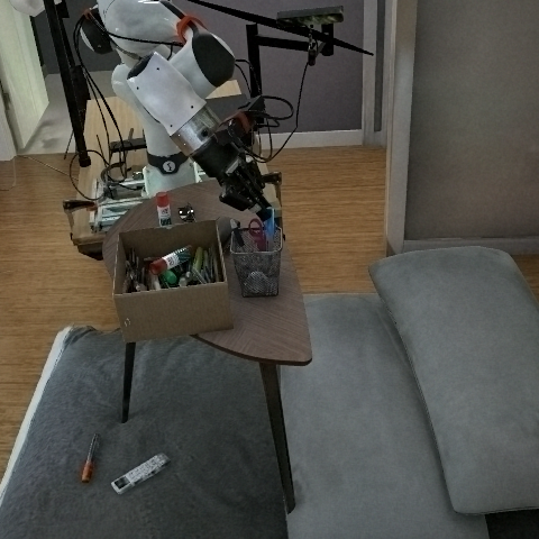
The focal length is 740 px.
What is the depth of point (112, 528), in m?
1.608
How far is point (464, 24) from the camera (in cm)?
267.5
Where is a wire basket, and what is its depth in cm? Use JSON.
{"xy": [245, 291], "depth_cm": 146.0}
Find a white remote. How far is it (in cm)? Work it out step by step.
Pixel: (148, 465)
Edge pixels: (114, 489), (167, 457)
Apparent span = √((167 − 114)² + (489 − 457)²) = 62 px
Physical span ≈ 13.9 cm
Depth = focal length × physical span ÷ apparent span = 740 × 13.9 ÷ 62 = 165.9 cm
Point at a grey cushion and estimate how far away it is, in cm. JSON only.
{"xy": [451, 305], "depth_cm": 168.4}
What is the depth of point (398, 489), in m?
1.455
